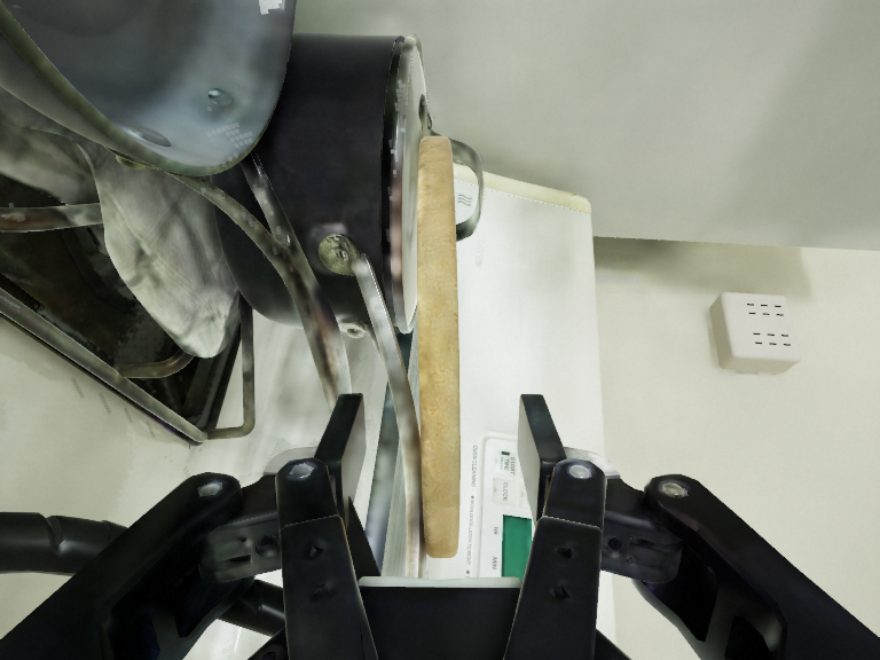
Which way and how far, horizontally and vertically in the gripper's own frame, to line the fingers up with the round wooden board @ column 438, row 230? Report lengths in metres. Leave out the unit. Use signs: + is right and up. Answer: [-0.001, +0.056]
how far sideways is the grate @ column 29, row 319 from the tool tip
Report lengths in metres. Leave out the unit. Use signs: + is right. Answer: -0.152
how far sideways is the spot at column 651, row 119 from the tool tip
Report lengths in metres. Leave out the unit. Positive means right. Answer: +0.188
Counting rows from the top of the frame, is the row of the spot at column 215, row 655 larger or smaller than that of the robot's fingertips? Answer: larger
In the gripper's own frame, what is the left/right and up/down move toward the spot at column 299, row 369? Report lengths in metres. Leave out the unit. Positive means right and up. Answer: [-0.116, -0.099]
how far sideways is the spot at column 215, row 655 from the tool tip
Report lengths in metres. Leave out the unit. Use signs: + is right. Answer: -0.143
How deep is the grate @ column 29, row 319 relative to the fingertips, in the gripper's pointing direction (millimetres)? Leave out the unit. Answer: 37
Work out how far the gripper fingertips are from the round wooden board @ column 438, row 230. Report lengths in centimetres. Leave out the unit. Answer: 5.8
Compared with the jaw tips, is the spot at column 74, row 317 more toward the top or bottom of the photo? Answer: top
